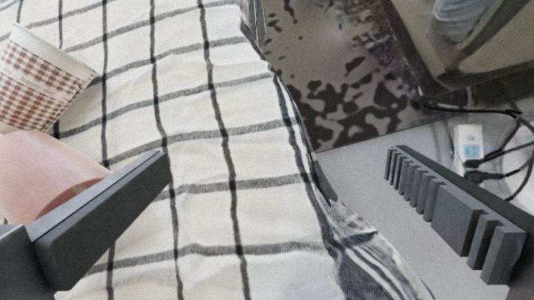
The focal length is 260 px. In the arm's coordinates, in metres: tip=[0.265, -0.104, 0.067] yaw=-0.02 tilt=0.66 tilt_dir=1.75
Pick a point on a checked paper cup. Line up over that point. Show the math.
Checked paper cup: at (30, 81)
Where the gripper would land: (301, 206)
Error right in the image ≈ -0.229 m
Error up in the image ≈ 0.112 m
Image right, in the arm's axes = (cos(yaw), sin(yaw)) = (cos(-0.02), sin(-0.02)) = (1.000, -0.020)
Image up, in the arm's axes = (-sin(yaw), cos(yaw)) = (0.020, 1.000)
Move = error right × image right + error up × image up = -0.229 × (1.000, -0.020) + 0.112 × (0.020, 1.000) = (-0.227, 0.117) m
Goal = tip + move = (0.265, -0.104) + (-0.227, 0.117) = (0.038, 0.013) m
Length of the move = √((-0.227)² + 0.117²) = 0.255 m
Already lined up (within 0.02 m)? 0.255 ≥ 0.02, so no
